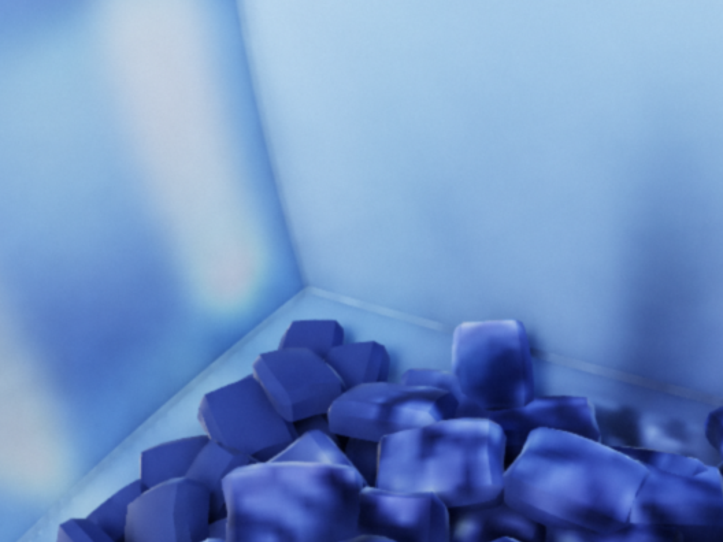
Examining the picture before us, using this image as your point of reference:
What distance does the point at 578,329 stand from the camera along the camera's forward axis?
0.23m

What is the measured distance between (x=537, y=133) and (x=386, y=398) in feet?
0.39

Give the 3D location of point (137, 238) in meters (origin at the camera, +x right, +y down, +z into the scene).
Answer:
(-0.111, -0.016, 0.247)

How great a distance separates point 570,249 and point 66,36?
9.42 inches

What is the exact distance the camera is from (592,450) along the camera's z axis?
0.16 meters

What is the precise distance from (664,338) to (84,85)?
278mm

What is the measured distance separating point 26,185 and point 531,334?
0.24 m

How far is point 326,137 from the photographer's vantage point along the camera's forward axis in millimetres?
269

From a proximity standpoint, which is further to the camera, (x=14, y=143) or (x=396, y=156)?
(x=396, y=156)

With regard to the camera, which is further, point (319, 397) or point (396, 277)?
point (396, 277)

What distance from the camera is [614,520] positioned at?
0.14m

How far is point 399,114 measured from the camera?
0.23m

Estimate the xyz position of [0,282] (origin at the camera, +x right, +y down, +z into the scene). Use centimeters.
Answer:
(-15.8, 0.3, 19.5)

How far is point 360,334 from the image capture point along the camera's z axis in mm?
294

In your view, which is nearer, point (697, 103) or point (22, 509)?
point (697, 103)

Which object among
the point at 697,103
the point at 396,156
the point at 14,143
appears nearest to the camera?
the point at 697,103

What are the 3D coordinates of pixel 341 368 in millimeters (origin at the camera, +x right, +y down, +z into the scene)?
(-10, 46, 247)

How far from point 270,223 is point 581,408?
20.2cm

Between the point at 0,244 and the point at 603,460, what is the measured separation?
250 millimetres

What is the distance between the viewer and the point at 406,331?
28.8 centimetres

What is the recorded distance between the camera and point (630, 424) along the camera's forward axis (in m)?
0.20

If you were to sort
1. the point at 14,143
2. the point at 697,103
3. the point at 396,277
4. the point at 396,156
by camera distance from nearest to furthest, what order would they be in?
the point at 697,103 → the point at 14,143 → the point at 396,156 → the point at 396,277

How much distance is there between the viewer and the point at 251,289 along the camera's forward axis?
31.0 centimetres
